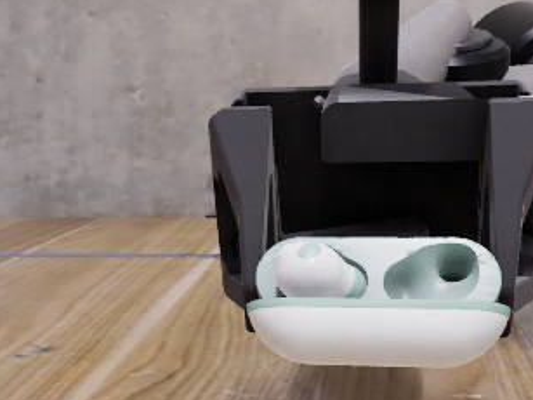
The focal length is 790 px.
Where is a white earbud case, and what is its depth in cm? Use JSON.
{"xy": [391, 324], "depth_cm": 17.3}
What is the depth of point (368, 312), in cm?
17.4
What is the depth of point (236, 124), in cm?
24.8
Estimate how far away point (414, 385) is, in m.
0.370
